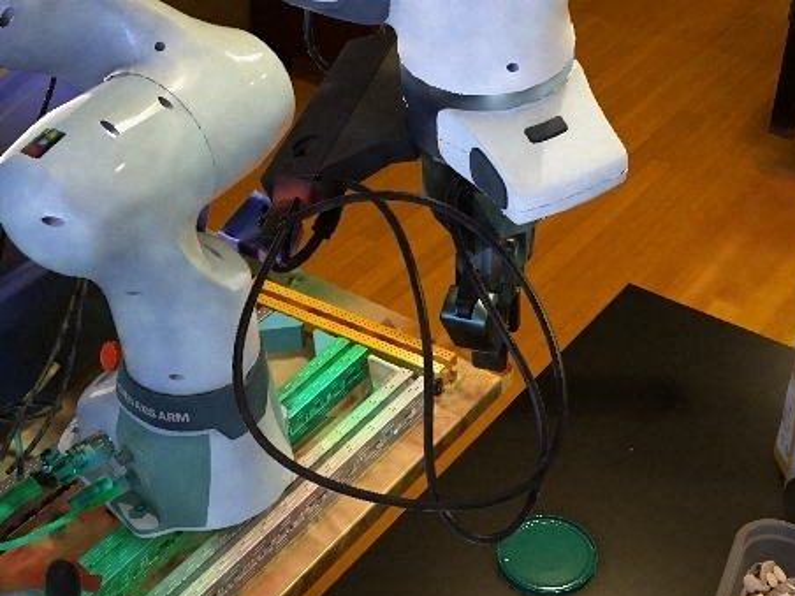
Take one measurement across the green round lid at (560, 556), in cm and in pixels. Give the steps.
Actual size ≈ 8.8 cm
Endpoints: (495, 556), (597, 556)
Size in pixels = 597 - 495 = 102 px
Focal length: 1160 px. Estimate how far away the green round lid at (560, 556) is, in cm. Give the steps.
Distance from the camera = focal length × actual size / size in pixels = 1160 × 8.8 / 102 = 100.1 cm
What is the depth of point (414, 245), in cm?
267.6
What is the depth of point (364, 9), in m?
0.539
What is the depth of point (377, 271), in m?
2.596
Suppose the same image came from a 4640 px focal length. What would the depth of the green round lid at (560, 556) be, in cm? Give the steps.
Distance from the camera = focal length × actual size / size in pixels = 4640 × 8.8 / 102 = 400.3 cm
